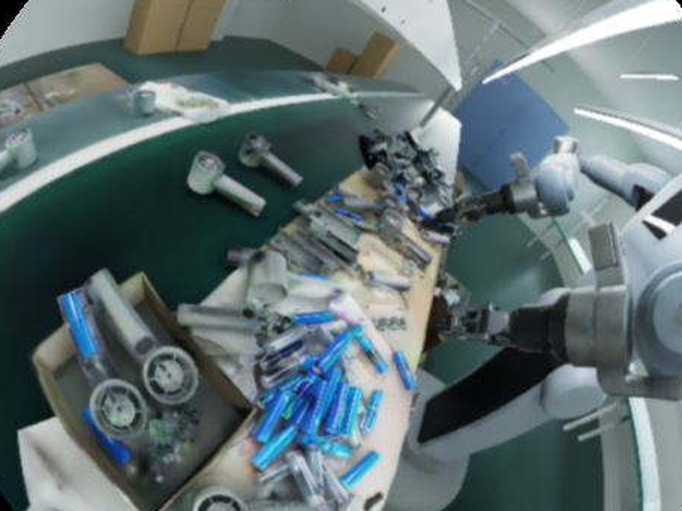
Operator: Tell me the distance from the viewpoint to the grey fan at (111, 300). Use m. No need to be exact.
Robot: 0.21 m
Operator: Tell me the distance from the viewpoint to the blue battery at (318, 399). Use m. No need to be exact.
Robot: 0.29 m
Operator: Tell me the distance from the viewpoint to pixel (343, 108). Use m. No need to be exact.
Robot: 1.17 m
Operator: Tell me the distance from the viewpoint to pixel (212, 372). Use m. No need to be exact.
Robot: 0.26 m
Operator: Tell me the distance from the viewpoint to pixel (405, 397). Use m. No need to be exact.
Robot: 0.40 m
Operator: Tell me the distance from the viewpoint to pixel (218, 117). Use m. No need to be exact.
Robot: 0.63 m
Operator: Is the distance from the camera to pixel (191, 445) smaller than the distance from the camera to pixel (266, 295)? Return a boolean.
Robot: True
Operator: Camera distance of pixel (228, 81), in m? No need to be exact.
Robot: 0.81 m
